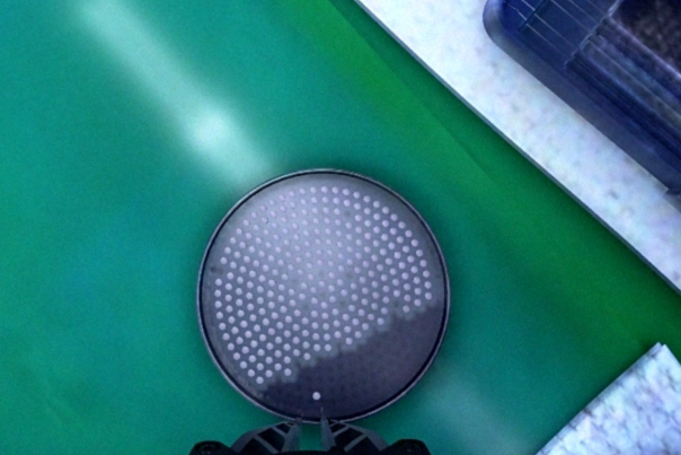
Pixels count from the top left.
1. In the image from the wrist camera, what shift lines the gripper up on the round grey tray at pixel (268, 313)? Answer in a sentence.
Along its own axes, the gripper should go toward the round grey tray at pixel (268, 313) by 1.7 centimeters left and 3.3 centimeters up.
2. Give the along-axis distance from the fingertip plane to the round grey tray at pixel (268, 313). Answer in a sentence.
Moving straight along its axis, the tool tip reaches the level of the round grey tray at pixel (268, 313) after 0.7 centimeters.
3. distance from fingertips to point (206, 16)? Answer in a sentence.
From the end effector fingertips to point (206, 16) it is 16.2 centimeters.
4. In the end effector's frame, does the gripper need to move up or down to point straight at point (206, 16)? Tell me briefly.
Go up.
